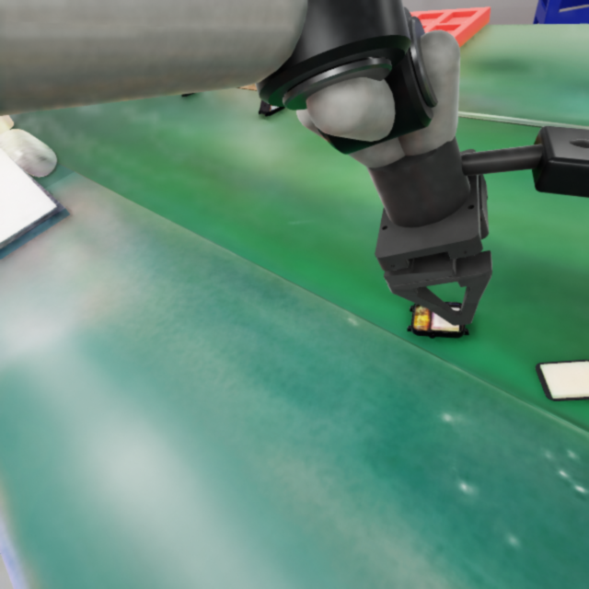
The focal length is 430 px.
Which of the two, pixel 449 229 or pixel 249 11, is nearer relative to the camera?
pixel 249 11

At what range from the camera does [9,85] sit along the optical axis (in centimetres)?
9.3

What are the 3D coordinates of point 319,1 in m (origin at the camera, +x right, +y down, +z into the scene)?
(0.008, -0.098, 0.144)

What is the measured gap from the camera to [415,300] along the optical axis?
0.313 m

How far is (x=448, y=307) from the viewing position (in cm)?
32.9

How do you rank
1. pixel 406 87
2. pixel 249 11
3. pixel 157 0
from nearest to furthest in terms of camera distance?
1. pixel 157 0
2. pixel 249 11
3. pixel 406 87

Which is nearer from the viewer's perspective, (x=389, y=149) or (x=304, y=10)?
(x=304, y=10)

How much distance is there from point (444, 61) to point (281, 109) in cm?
68.3

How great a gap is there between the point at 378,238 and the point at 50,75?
0.750ft

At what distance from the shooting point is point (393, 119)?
20.5cm

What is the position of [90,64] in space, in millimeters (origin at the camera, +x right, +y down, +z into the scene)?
(-48, -54, 101)

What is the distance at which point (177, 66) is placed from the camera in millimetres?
118

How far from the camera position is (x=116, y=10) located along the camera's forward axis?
3.79 inches

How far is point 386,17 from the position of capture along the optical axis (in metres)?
0.150

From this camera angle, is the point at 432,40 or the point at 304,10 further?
the point at 432,40

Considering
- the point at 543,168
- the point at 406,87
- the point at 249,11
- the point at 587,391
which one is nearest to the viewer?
the point at 249,11

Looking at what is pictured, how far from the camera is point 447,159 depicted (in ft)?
0.841

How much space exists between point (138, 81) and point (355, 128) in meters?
0.093

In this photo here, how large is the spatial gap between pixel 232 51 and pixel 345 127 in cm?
6.3

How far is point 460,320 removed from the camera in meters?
0.333

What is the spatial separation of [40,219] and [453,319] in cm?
66.6

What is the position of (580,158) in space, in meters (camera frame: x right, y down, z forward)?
(0.157, -0.075, 0.236)
